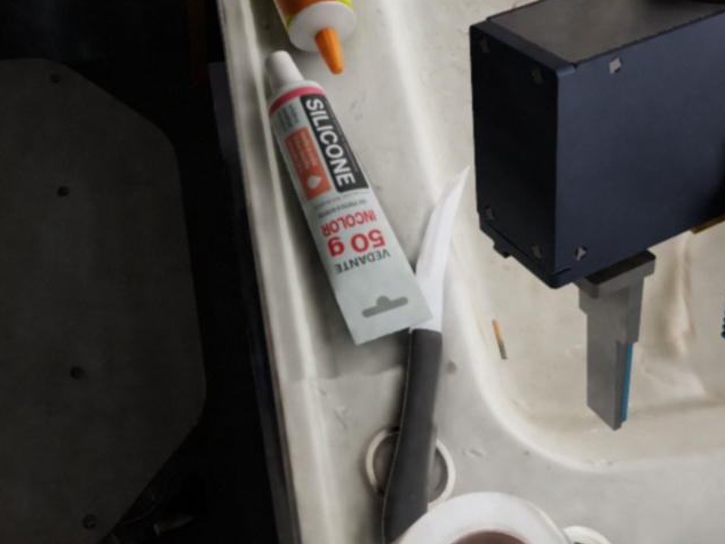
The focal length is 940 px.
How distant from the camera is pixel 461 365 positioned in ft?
1.458

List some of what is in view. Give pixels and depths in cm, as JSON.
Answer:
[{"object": "small white ring", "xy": [581, 537], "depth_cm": 39.9}, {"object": "silicone tube", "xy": [318, 150], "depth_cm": 44.8}, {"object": "dark handled knife", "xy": [424, 409], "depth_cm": 41.6}]

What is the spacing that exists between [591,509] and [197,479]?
78.4 centimetres

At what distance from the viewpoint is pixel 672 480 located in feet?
1.409

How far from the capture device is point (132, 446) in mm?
857

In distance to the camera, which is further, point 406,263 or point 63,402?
point 63,402

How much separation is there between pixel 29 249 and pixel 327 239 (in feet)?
1.891

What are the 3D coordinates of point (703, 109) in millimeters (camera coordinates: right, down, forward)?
(101, -48, 279)

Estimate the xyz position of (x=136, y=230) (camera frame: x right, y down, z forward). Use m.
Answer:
(-0.228, -0.042, 0.947)

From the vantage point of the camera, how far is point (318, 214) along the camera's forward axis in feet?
1.452

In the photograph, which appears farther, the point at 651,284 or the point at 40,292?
the point at 40,292

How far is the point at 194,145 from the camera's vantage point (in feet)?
4.801

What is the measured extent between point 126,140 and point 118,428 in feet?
1.019

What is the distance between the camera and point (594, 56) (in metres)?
0.250

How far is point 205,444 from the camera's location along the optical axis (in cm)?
100.8

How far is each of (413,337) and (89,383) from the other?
1.731ft

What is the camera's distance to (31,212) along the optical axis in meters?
0.942

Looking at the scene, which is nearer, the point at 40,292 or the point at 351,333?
the point at 351,333
